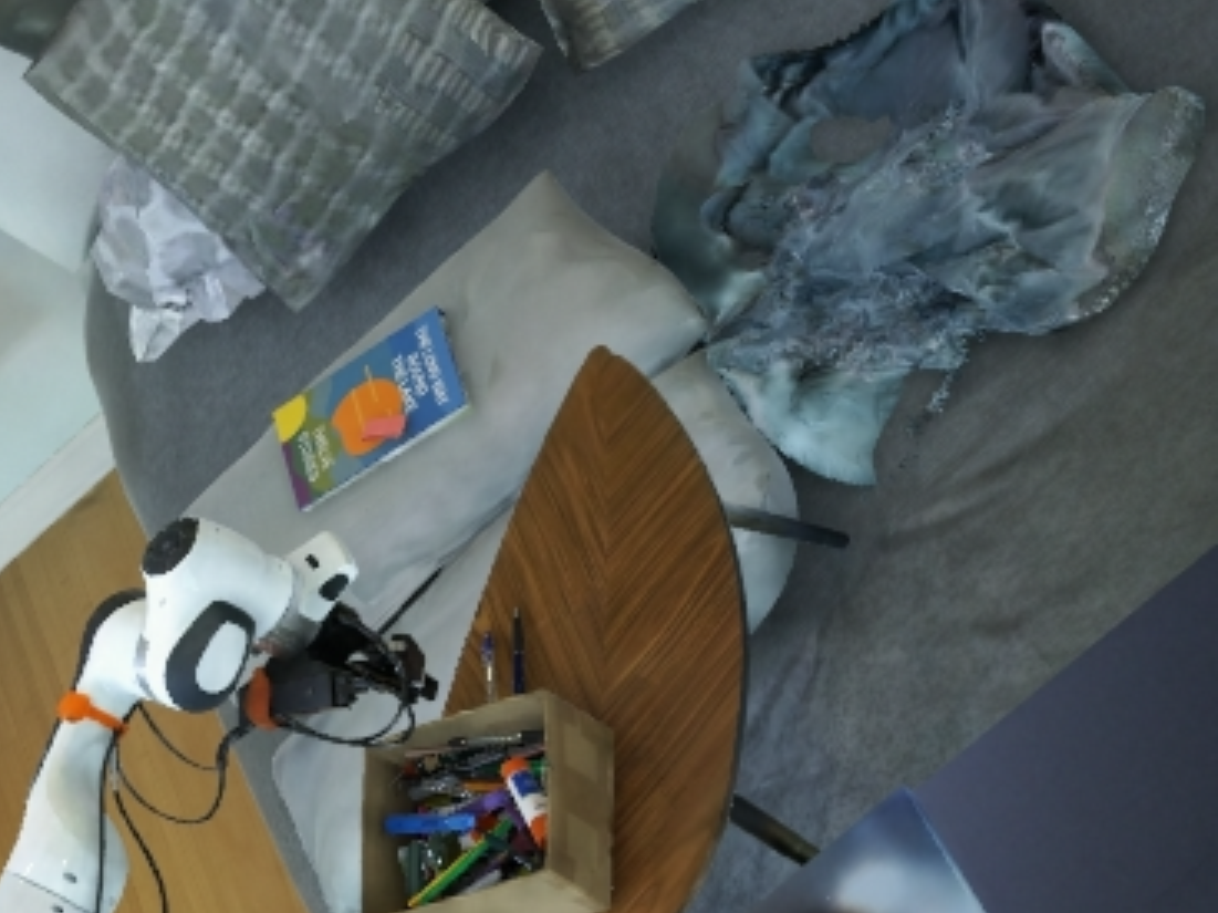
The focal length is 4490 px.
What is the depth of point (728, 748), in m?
4.35
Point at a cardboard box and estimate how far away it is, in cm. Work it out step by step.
Location: (579, 815)
Opposite edges: (361, 823), (613, 823)
Apparent span = 613 - 361 = 252 px
Actual span ≈ 26.2 cm
Depth = focal length · actual span / apparent span = 4490 · 26.2 / 252 = 466.8 cm
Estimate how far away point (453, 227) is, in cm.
561.9
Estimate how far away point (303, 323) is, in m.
5.74
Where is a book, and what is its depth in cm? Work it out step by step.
Location: (336, 413)
Opposite edges: (285, 459), (454, 359)
Apparent span = √((454 - 285)² + (459 - 359)²) = 196 px
Actual span ≈ 23.9 cm
Depth = focal length · actual span / apparent span = 4490 · 23.9 / 196 = 547.5 cm
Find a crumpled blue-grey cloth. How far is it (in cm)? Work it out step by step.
Location: (857, 253)
Opposite edges: (707, 348), (1095, 53)
Apparent span = √((1095 - 707)² + (348 - 53)²) = 487 px
Actual span ≈ 54.3 cm
Depth = focal length · actual span / apparent span = 4490 · 54.3 / 487 = 500.6 cm
